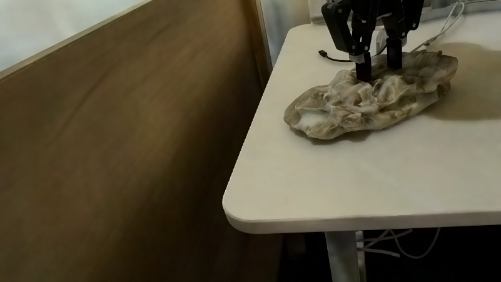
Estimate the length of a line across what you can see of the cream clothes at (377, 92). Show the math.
Physical size ≈ 23.4 cm
Edges: (294, 129), (455, 58)
Size in the image = √((455 - 294)² + (129 - 58)²) = 176 px
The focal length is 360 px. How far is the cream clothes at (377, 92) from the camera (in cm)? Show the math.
Distance from the camera = focal length × physical size / size in the image = 360 × 23.4 / 176 = 47.9 cm
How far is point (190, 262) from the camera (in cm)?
48.9
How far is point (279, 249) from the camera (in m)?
1.01
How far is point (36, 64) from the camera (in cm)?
27.3
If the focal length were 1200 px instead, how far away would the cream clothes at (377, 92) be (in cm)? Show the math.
Distance from the camera = focal length × physical size / size in the image = 1200 × 23.4 / 176 = 159.5 cm
